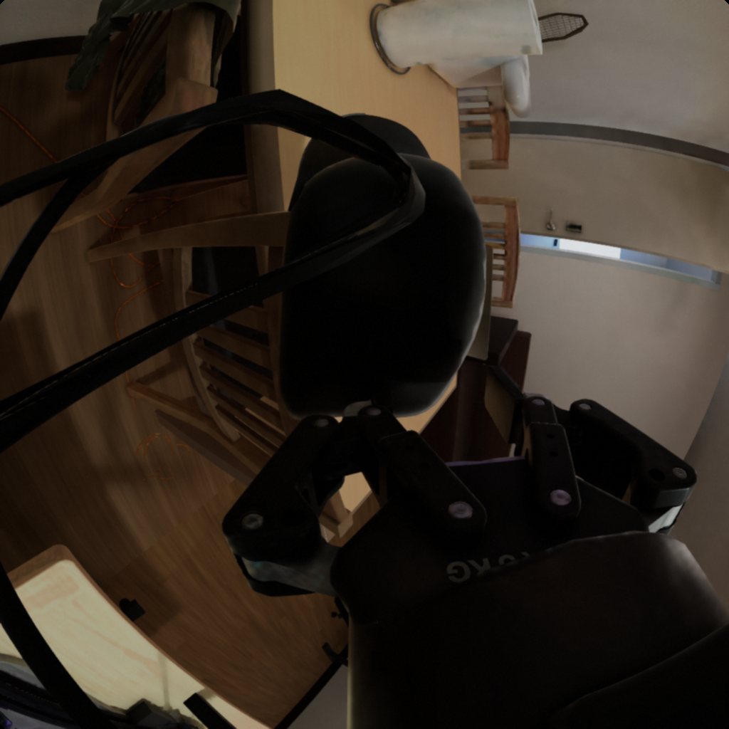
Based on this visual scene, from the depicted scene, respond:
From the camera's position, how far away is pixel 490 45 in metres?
0.395

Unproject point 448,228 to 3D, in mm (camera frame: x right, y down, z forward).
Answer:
(46, -74, 178)

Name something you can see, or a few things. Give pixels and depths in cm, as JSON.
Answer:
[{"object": "chair", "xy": [510, 218], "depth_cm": 126.0}, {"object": "paper towel roll", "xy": [456, 31], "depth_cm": 39.0}]

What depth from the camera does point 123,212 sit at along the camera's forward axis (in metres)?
0.811

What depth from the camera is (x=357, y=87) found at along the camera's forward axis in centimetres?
45.8

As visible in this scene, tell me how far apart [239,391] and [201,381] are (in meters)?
0.153

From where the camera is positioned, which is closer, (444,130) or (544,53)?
(444,130)

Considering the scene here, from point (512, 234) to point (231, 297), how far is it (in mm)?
1502

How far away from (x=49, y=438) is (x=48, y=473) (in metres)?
0.115

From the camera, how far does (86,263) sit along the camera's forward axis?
2.493ft

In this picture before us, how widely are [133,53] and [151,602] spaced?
1.757m

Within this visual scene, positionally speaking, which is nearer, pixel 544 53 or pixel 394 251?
pixel 394 251

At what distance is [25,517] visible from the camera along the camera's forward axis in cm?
65.0

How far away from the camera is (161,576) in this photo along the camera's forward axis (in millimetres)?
1124

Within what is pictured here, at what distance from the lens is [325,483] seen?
0.399 ft

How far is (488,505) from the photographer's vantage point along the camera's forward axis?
0.080m

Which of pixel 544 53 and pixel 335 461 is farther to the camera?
pixel 544 53

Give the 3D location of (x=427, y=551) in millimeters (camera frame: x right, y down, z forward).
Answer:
(14, 41, 69)
